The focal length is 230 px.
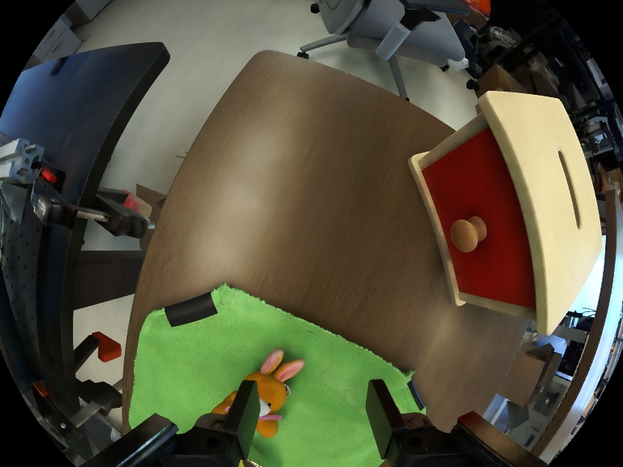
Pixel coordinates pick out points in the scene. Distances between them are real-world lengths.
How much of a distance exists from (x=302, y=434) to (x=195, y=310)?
6.31 inches

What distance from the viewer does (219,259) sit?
0.563 ft

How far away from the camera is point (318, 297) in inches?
6.92

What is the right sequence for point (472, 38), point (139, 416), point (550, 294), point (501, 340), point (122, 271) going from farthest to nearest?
point (472, 38)
point (122, 271)
point (501, 340)
point (139, 416)
point (550, 294)

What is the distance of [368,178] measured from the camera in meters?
0.185

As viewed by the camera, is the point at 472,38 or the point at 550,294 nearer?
the point at 550,294

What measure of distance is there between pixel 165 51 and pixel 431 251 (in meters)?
0.323

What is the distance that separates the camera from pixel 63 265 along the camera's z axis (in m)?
0.119

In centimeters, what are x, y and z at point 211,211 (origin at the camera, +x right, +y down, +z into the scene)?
(-8.1, -1.8, 17.3)

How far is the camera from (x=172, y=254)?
6.63 inches

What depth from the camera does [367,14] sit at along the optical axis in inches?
16.28

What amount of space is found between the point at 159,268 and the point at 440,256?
0.821 ft

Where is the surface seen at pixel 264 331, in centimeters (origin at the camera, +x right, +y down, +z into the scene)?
(-3.7, 7.6, 16.5)

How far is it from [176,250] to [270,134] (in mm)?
127

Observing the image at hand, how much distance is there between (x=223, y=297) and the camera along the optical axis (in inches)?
6.37

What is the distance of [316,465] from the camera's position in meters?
0.160

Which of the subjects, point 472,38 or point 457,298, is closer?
point 457,298
